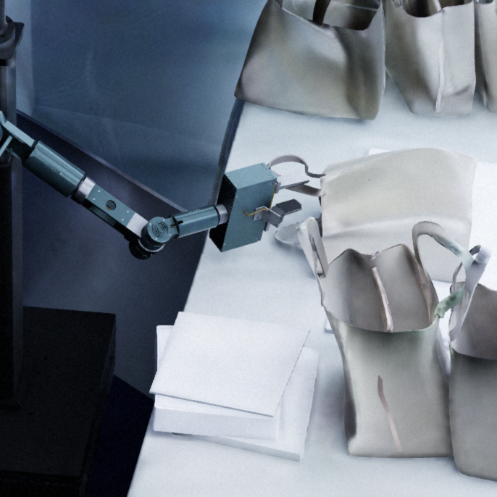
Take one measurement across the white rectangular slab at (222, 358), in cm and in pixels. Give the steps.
Physical span ~ 20.8 cm
Edges: (165, 347), (291, 372)
Span in pixels = sqrt((291 - 165)**2 + (372 - 347)**2) = 128 px
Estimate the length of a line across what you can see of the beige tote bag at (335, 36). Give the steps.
Physical span ~ 25.8 cm
Edges: (260, 12), (385, 52)
Span in pixels = sqrt((385 - 260)**2 + (52 - 12)**2) = 131 px
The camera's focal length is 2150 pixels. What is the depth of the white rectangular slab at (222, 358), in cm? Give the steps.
Distance from the camera = focal length * physical span / span in pixels = 2150 * 20.8 / 128 = 349.4 cm
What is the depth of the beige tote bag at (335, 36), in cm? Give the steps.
Distance from the camera = focal length * physical span / span in pixels = 2150 * 25.8 / 131 = 423.4 cm
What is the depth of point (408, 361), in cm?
324.9
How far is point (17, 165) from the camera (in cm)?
402.9
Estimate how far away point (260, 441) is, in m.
3.327
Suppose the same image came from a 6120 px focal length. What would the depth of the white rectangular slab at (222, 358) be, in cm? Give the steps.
Distance from the camera = focal length * physical span / span in pixels = 6120 * 20.8 / 128 = 994.5 cm
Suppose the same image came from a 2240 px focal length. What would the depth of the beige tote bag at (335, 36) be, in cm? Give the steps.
Distance from the camera = focal length * physical span / span in pixels = 2240 * 25.8 / 131 = 441.2 cm
